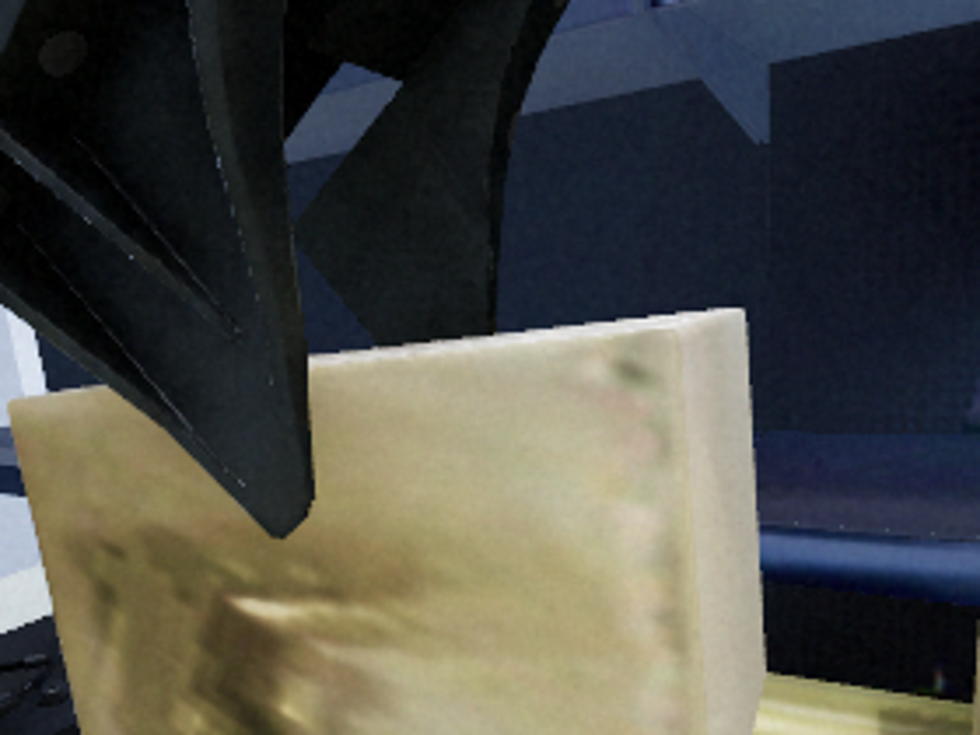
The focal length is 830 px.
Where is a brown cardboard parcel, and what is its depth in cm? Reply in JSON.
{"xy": [596, 526], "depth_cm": 12.4}
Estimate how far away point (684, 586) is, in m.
0.121
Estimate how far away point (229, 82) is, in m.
0.116
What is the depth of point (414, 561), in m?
0.139
